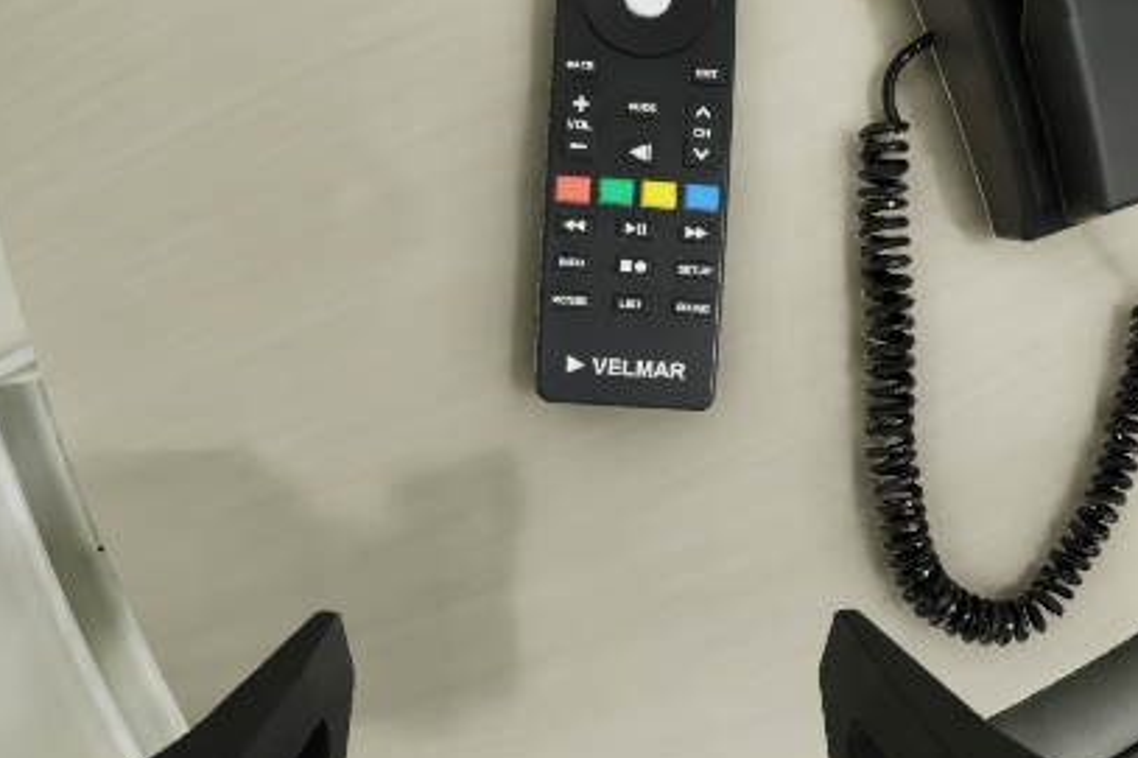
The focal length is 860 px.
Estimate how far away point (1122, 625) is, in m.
0.225
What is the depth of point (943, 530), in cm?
22.6
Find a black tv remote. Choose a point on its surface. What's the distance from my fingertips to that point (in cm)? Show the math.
Where the fingertips would meet: at (588, 647), depth ≈ 11.1 cm
Black tv remote: at (661, 236), depth ≈ 21.0 cm
Forward = object depth - fingertip depth = 21.0 - 11.1 = 9.9 cm
Right of the fingertips ≈ 2.0 cm
Down from the fingertips ≈ -6.4 cm
Distance = √(forward² + right² + down²) = √(9.9² + 2.0² + (-6.4)²) = 12.0 cm
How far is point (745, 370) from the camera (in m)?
0.228
